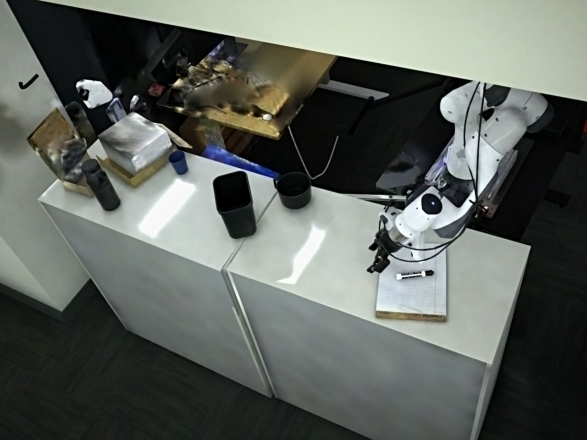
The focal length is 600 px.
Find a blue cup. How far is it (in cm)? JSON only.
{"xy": [179, 165], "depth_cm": 239.5}
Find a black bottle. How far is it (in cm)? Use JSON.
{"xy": [110, 196], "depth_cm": 231.6}
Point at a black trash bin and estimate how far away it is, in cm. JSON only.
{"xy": [239, 192], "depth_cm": 223.4}
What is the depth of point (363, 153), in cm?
387.9
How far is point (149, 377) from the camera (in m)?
3.053
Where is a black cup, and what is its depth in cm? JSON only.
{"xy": [291, 198], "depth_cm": 216.2}
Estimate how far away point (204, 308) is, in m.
2.445
